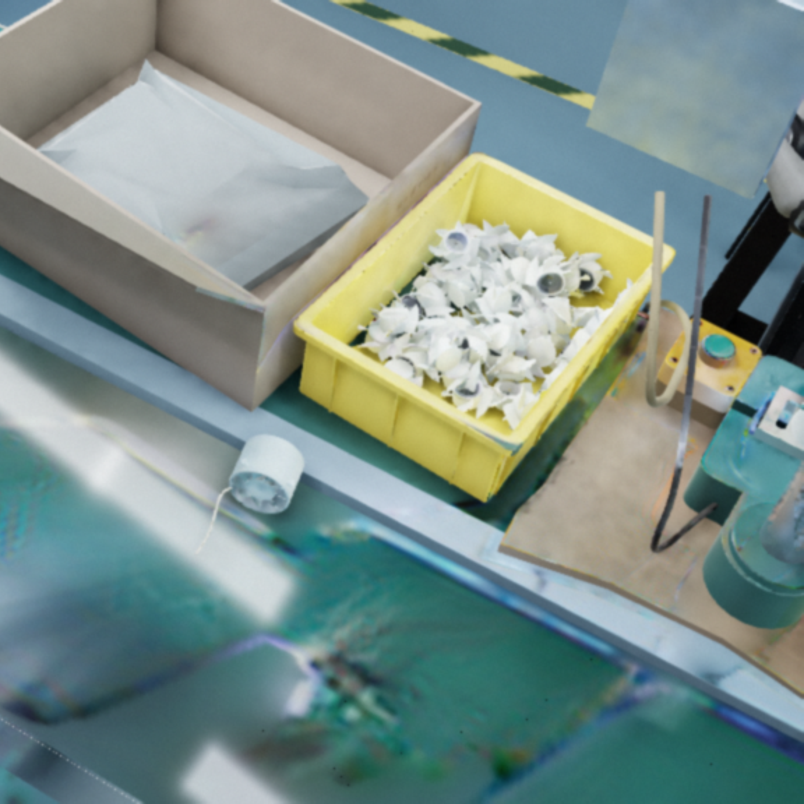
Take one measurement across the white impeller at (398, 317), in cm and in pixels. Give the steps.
Physical span ~ 4.3 cm
Opposite edges: (370, 323), (418, 313)
Span in the image = sqrt((418 - 370)**2 + (323 - 313)**2) = 49 px
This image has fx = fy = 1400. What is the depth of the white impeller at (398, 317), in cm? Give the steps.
Distance from the camera = focal length * physical span / span in the image = 1400 * 4.3 / 49 = 122.9 cm
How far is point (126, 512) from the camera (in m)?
1.11
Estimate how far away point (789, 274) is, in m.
2.44
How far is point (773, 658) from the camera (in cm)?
105.6
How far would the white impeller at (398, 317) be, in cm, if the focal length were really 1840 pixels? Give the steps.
Distance from the camera = focal length * physical span / span in the image = 1840 * 4.3 / 49 = 161.5 cm
